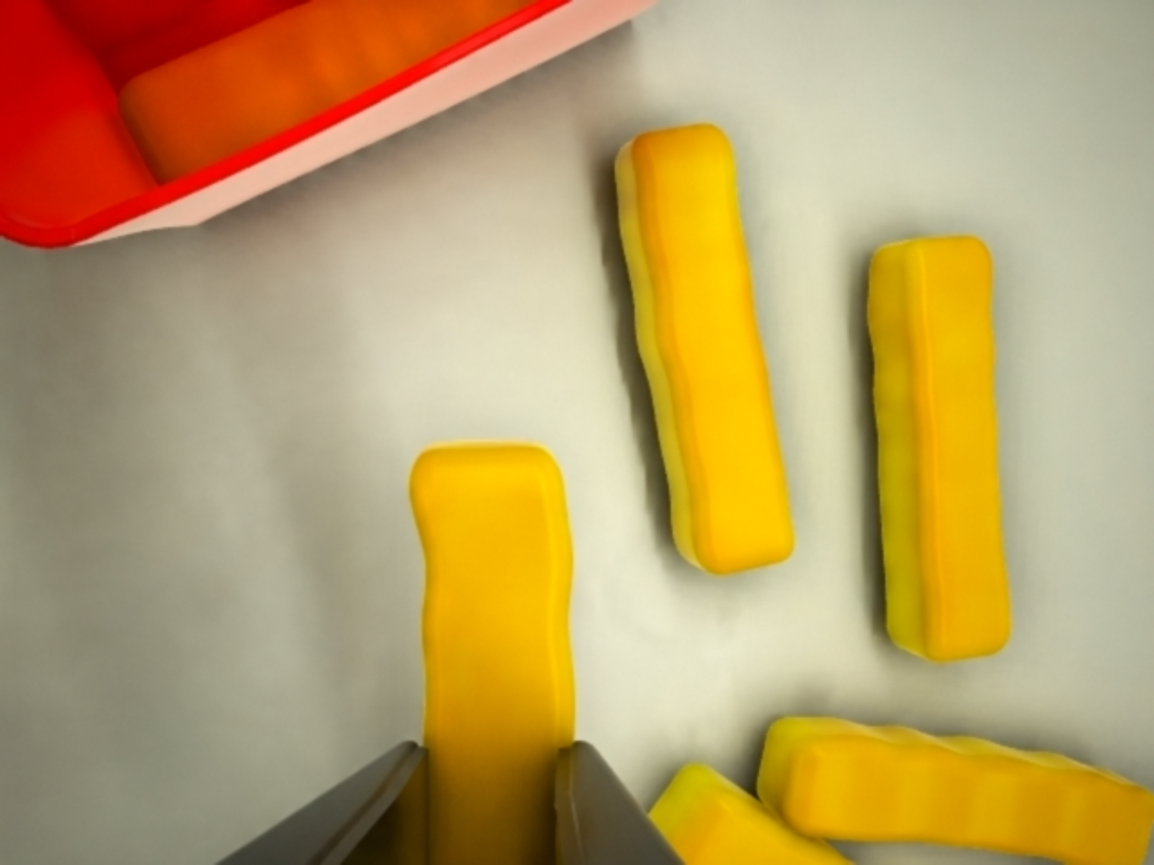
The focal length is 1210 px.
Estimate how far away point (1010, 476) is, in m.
0.161
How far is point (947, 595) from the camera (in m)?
0.146
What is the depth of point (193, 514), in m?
0.139
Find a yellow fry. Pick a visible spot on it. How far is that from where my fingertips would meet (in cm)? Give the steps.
Where the fingertips would meet: pixel (491, 779), depth ≈ 10.3 cm
Yellow fry: pixel (933, 795), depth ≈ 14.7 cm
Ahead = object depth − fingertip depth = 14.7 − 10.3 = 4.4 cm
Right of the fingertips ≈ 5.1 cm
Down from the fingertips ≈ 1.5 cm
Straight-line distance = √(ahead² + right² + down²) = √(4.4² + 5.1² + 1.5²) = 6.9 cm
